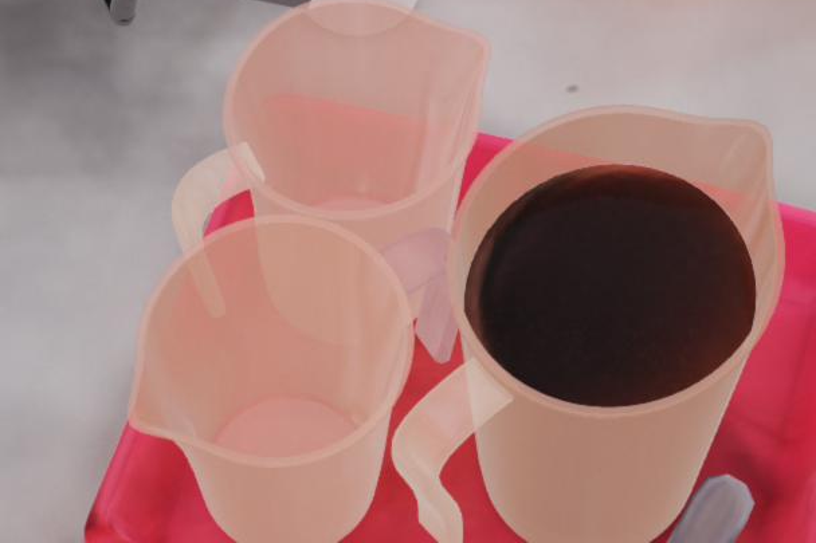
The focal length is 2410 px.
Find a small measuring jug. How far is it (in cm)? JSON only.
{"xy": [303, 436], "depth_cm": 95.3}
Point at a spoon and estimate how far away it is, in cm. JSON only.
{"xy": [722, 506], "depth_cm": 75.7}
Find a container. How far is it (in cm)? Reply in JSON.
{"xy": [585, 283], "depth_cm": 83.5}
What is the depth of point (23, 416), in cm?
95.5
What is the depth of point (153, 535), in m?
0.929
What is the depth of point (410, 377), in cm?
96.9
